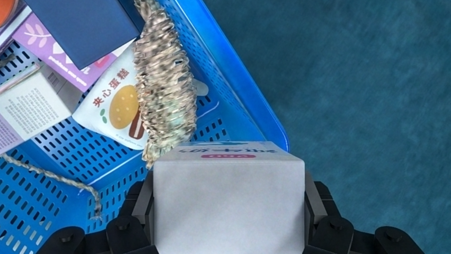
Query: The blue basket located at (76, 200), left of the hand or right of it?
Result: left
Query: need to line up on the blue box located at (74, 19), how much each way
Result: 0.103 metres left / 0.067 metres up
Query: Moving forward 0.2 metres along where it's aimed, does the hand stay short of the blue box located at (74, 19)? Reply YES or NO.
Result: NO
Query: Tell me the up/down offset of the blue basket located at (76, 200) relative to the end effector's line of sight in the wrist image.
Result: 0.134 metres down
